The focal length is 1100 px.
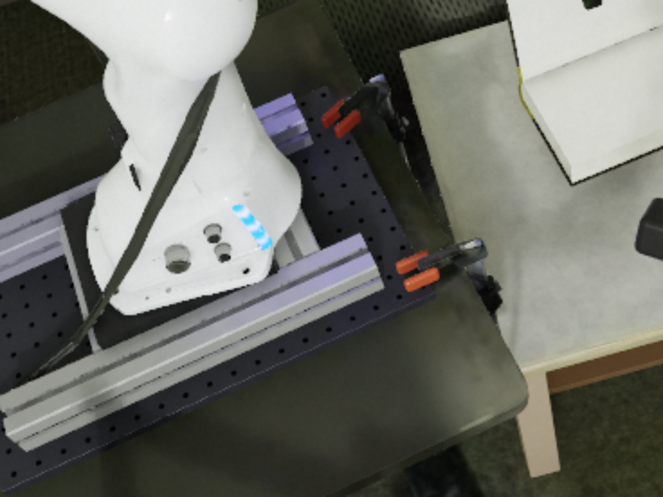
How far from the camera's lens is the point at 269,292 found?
108.4 centimetres

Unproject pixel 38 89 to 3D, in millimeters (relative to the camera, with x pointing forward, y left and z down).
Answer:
(2402, 633, -346)

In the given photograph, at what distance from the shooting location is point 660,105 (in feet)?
4.587

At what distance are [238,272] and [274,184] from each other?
0.303 feet

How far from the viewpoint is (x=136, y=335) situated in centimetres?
107.9

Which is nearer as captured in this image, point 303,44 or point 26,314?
point 26,314

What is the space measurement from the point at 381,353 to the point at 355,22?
31.77 inches

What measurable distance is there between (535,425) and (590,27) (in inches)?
22.00

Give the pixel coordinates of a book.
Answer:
[613,117]

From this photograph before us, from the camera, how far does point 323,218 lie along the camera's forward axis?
1.159 metres

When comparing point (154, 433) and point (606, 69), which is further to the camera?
point (606, 69)

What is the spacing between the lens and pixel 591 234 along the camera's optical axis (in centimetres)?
142.3

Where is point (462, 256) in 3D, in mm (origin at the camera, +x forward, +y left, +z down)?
(1086, -129, 8)

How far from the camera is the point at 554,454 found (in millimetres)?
1668

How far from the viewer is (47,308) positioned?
117.3 centimetres

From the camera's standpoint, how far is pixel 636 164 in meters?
1.460

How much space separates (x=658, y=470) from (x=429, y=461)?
1.157 ft

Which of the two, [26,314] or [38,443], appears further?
[26,314]
